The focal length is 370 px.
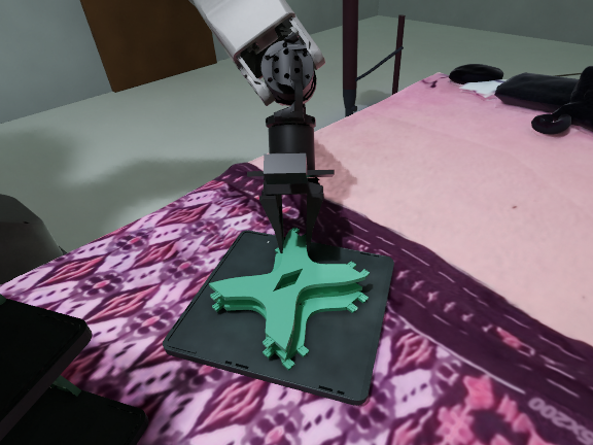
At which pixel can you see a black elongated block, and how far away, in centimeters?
(520, 94), 85.9 centimeters

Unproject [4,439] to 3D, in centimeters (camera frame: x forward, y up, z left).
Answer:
(35.3, -18.9, 25.2)

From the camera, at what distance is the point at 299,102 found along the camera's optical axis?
1.399 ft

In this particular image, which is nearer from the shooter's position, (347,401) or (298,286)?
(347,401)

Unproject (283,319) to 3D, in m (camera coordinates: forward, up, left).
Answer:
(0.392, -0.101, 0.012)

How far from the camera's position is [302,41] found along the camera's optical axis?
1.511ft

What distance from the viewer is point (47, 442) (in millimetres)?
347

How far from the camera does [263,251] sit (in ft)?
1.710

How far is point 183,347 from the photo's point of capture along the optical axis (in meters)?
0.411

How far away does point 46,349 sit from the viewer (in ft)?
0.858

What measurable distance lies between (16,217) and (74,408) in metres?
0.670

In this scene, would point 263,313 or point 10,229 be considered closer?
point 263,313

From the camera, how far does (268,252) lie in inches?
20.43

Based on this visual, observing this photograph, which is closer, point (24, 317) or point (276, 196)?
point (24, 317)

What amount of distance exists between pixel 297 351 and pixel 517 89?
0.860 m

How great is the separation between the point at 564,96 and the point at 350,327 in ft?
2.738

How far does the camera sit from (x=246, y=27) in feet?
1.464

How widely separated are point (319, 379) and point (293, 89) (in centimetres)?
31.3
